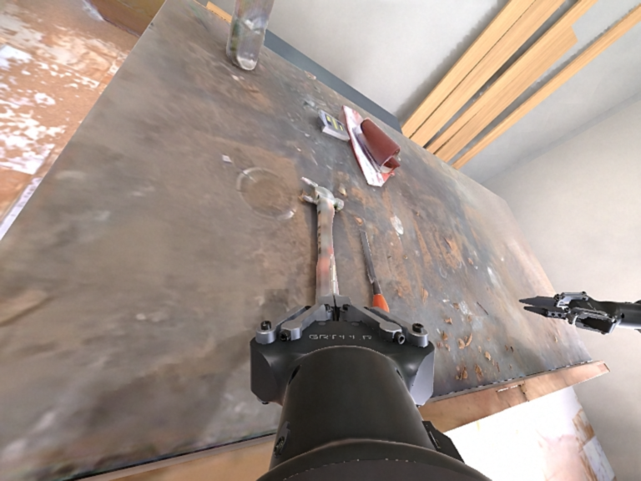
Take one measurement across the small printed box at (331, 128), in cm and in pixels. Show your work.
Actual span ≈ 8.7 cm
Opposite edges: (317, 118), (348, 139)
Apparent span = sqrt((348 - 317)^2 + (139 - 118)^2) = 37 px
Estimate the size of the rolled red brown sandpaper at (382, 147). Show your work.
Actual span ≈ 14.3 cm
Opposite edges: (364, 119), (395, 167)
Apparent span = sqrt((395 - 364)^2 + (167 - 119)^2) = 57 px
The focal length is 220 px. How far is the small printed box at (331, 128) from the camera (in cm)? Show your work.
Depth = focal length * actual span / apparent span = 220 * 8.7 / 37 = 51.7 cm
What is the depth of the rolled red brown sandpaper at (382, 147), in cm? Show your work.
Depth = focal length * actual span / apparent span = 220 * 14.3 / 57 = 55.2 cm
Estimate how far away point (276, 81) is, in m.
0.498
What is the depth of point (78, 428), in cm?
16.3
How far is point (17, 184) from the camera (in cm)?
77.0
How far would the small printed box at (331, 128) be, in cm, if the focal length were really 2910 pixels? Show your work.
Depth = focal length * actual span / apparent span = 2910 * 8.7 / 37 = 684.2 cm
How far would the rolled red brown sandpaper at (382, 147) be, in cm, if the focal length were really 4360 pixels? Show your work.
Depth = focal length * actual span / apparent span = 4360 * 14.3 / 57 = 1093.8 cm
